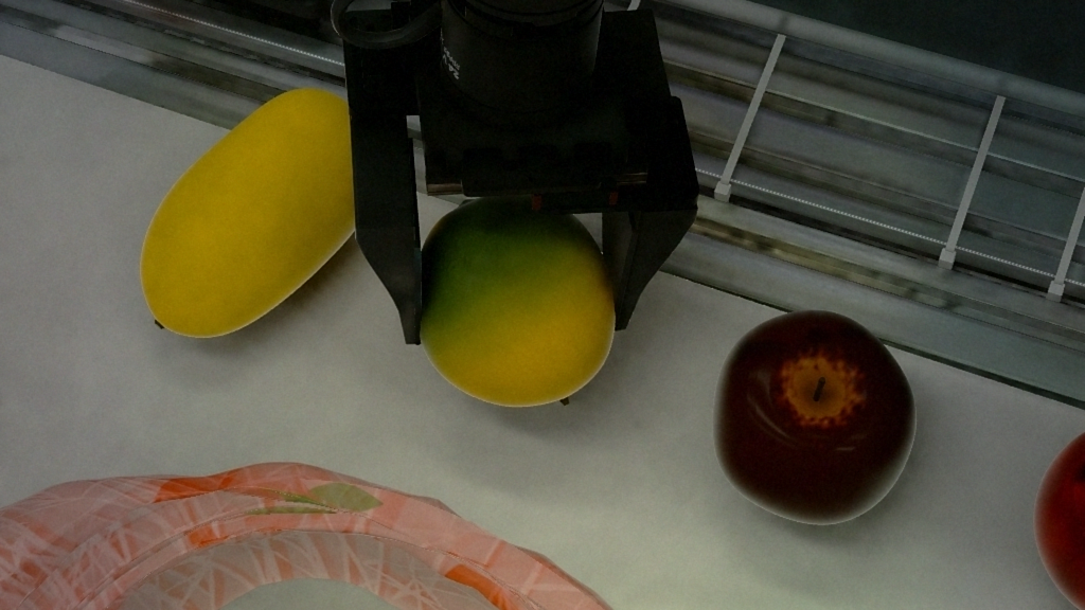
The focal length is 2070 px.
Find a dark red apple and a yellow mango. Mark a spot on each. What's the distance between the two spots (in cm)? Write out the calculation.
Dark red apple: pixel (781, 410), depth: about 76.1 cm
Yellow mango: pixel (291, 156), depth: about 84.2 cm
Gap in the image plane: about 21.4 cm
Depth gap = 84.2 - 76.1 = 8.1 cm
Total distance = sqrt(gap in the image plane^2 + depth gap^2) = sqrt(21.4^2 + 8.1^2) = 22.9 cm
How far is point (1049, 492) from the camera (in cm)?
76.4
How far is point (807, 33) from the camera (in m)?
0.93
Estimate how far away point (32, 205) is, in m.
0.92
